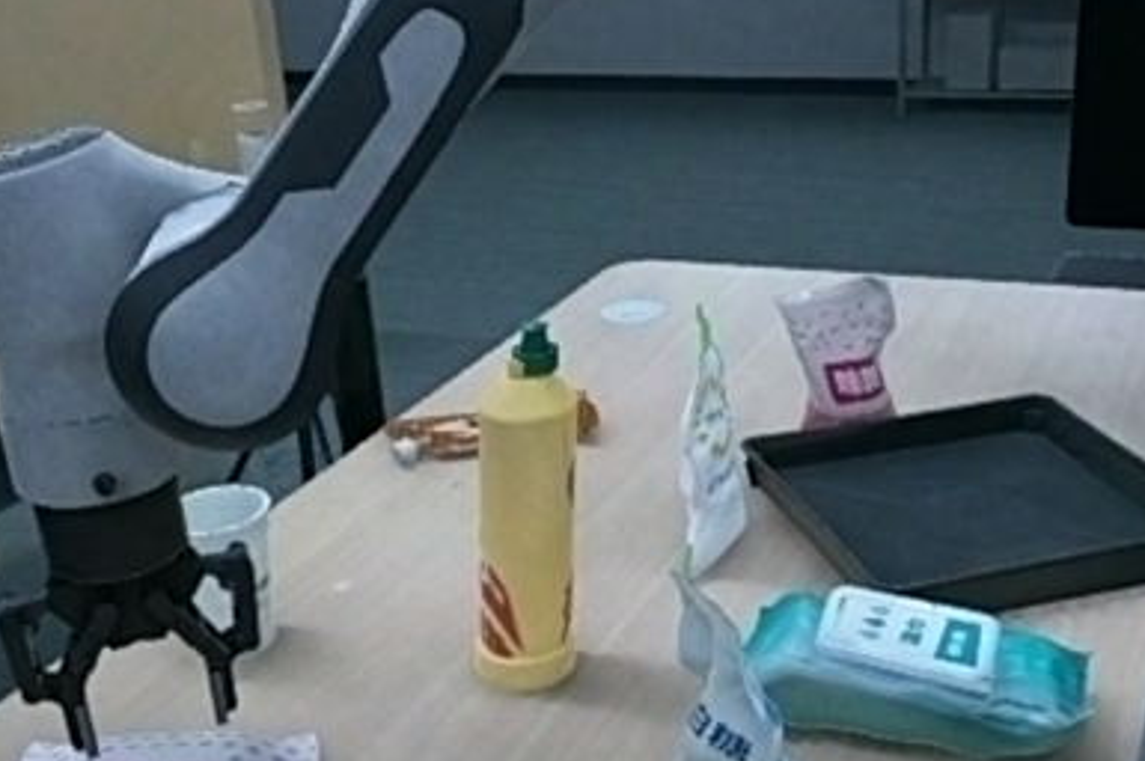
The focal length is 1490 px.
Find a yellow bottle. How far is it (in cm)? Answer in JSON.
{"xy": [518, 515], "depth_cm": 91.5}
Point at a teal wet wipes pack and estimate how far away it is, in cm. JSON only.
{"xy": [932, 691], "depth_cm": 85.7}
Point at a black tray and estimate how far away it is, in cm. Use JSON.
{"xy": [855, 494], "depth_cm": 119.1}
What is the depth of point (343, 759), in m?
0.897
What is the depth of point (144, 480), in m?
0.759
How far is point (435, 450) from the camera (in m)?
1.315
